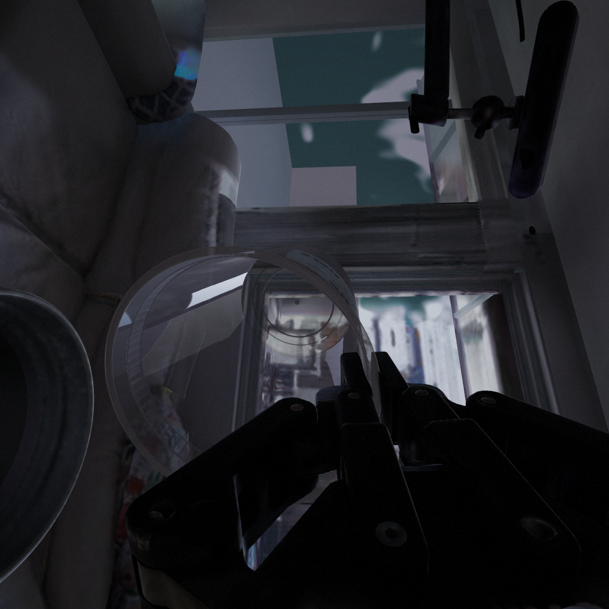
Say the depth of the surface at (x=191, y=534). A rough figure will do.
Estimated at 3 inches.

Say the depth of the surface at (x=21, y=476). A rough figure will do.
Estimated at 6 inches.

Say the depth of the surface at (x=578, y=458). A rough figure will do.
Estimated at 4 inches.

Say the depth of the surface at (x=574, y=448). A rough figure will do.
Estimated at 4 inches.

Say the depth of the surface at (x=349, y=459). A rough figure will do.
Estimated at 3 inches.

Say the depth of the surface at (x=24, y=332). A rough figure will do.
Estimated at 6 inches.

